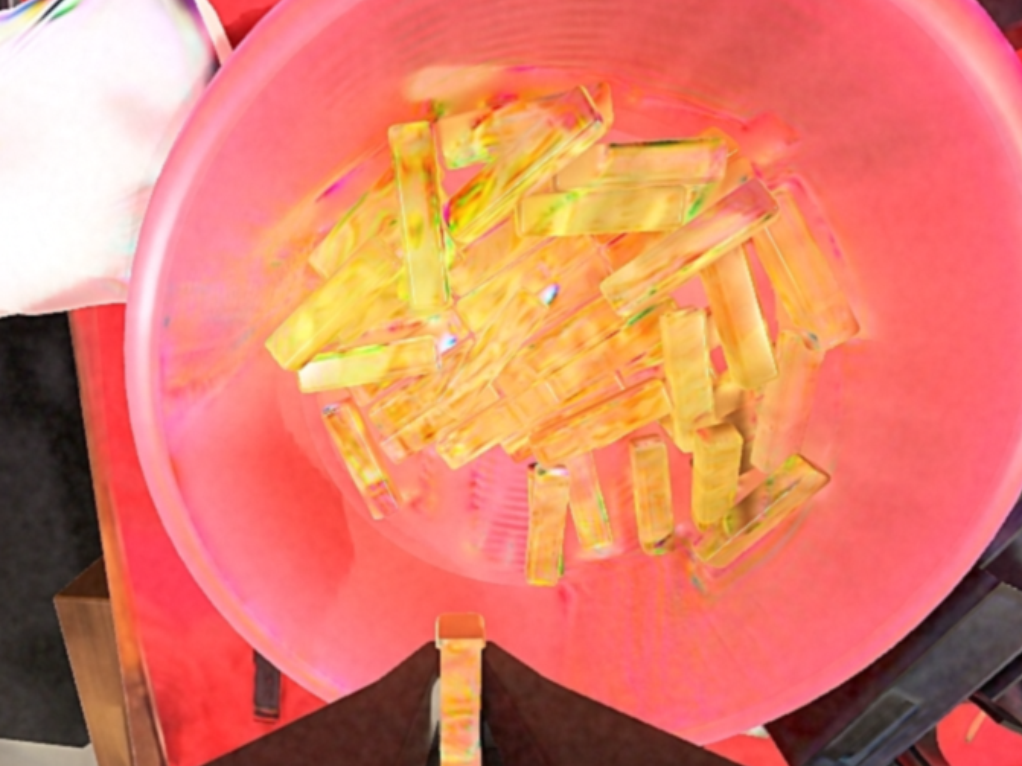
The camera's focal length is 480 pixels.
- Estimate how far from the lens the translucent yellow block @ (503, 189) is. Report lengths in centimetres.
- Estimated at 10.0 cm.
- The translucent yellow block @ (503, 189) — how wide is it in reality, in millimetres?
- 10 mm or so.
